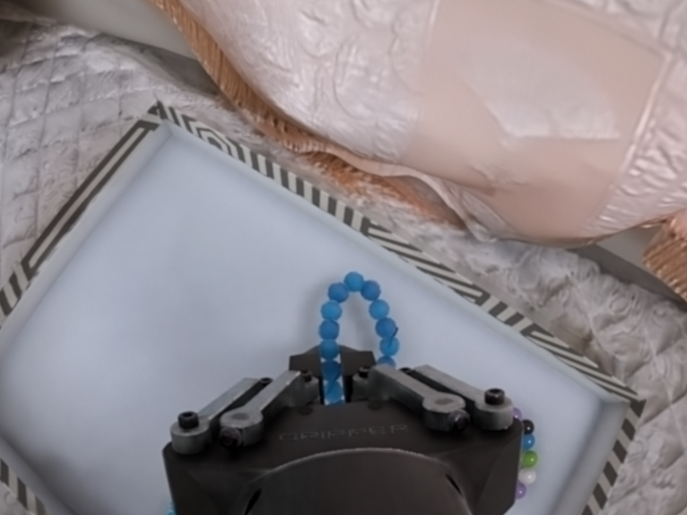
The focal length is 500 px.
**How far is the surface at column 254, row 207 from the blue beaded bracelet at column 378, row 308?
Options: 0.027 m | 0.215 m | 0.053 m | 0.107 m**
0.107 m

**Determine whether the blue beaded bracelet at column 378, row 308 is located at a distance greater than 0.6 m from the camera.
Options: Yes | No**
No

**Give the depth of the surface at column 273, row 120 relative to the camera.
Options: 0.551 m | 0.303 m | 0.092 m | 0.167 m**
0.303 m

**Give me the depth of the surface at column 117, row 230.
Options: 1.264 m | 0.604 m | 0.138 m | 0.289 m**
0.289 m

